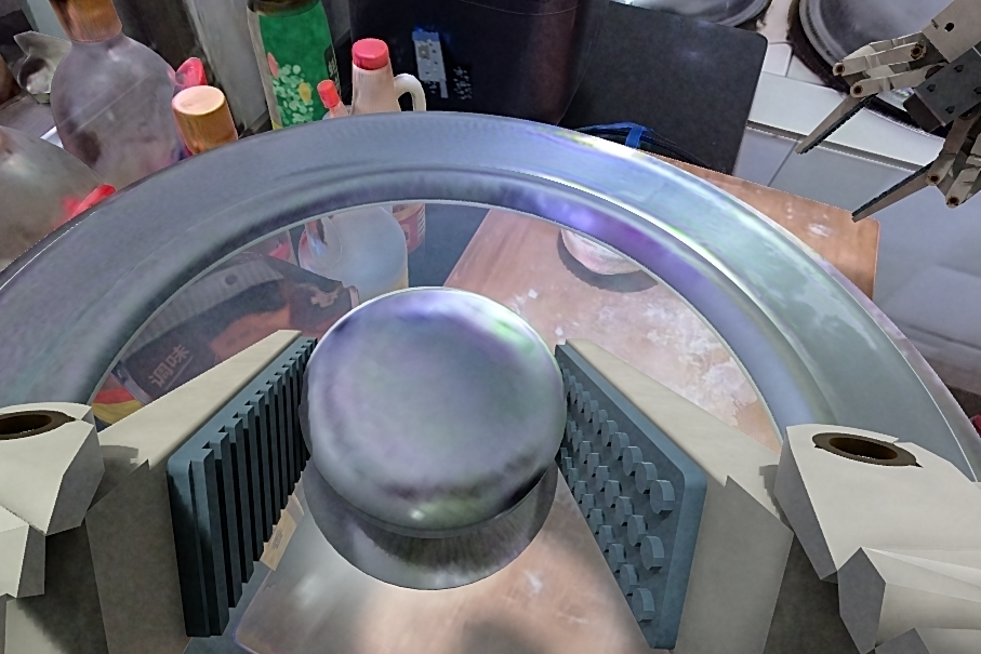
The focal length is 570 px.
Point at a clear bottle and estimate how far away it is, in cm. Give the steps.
Location: (369, 90)
Opposite edges: (319, 92), (420, 83)
Span in pixels = √((420 - 319)² + (92 - 83)²) = 101 px
Physical span ≈ 8.2 cm
Depth = focal length × physical span / span in pixels = 570 × 8.2 / 101 = 46.3 cm
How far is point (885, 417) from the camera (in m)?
0.132
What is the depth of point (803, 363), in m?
0.132
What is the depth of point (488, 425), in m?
0.084
